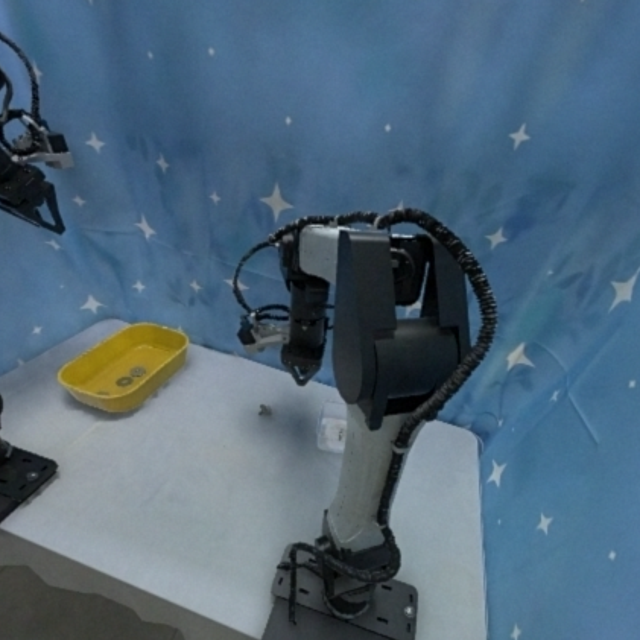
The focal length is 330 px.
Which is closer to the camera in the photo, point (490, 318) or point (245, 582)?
point (490, 318)

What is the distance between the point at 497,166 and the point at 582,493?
0.451 meters

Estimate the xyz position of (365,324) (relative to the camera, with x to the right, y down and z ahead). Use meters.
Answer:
(0.033, 0.010, 0.221)

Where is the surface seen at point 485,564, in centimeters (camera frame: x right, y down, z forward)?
(27.5, 40.9, 45.4)

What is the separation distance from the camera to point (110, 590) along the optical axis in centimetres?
45.7

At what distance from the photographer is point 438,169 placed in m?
0.529

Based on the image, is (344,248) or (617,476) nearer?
(344,248)

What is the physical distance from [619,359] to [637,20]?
37.3 cm

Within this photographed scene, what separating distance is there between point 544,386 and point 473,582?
345 mm

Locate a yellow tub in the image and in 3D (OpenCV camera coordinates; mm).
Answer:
(158, 347), at (-396, 96, 844)

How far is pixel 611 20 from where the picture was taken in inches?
16.61

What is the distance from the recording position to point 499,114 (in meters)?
0.478

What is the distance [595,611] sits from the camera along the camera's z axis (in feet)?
0.842

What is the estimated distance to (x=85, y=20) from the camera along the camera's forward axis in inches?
24.97

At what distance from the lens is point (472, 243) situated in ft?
1.804

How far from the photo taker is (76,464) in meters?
0.548

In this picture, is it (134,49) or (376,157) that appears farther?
(134,49)

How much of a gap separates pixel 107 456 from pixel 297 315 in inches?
17.04
